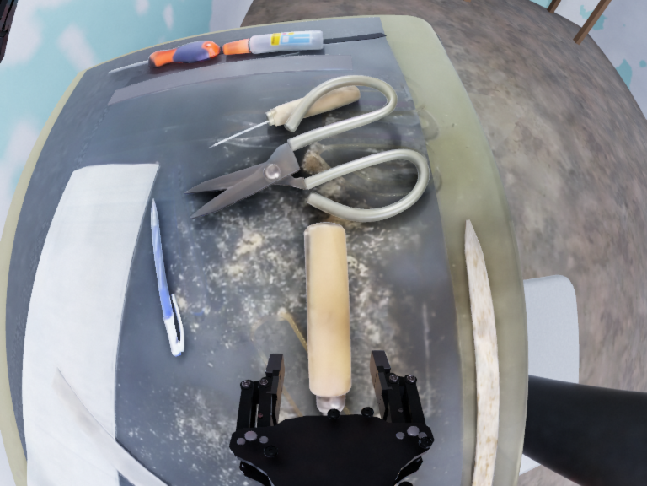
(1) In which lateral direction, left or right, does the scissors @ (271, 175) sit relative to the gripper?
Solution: left
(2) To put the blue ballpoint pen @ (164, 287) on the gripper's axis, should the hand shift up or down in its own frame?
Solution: up
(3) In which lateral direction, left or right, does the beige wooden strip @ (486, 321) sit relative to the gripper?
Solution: right
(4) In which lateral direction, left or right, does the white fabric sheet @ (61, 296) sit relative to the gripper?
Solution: left
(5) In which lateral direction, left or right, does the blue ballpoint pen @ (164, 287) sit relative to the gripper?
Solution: left
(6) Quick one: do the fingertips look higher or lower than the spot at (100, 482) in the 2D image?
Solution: higher
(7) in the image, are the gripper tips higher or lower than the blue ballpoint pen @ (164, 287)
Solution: lower
